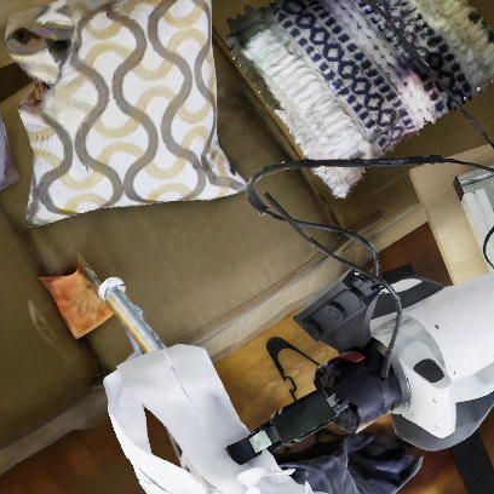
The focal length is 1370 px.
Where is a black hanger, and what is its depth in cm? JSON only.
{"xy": [274, 346], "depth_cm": 313.5}
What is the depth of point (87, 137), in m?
2.641
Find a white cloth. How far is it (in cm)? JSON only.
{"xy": [139, 377], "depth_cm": 130.5}
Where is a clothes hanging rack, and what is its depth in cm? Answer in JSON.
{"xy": [144, 339], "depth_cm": 146.8}
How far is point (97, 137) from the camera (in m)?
2.641
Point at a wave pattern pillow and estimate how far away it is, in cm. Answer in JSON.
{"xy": [108, 142], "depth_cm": 264.6}
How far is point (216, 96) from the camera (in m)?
2.730
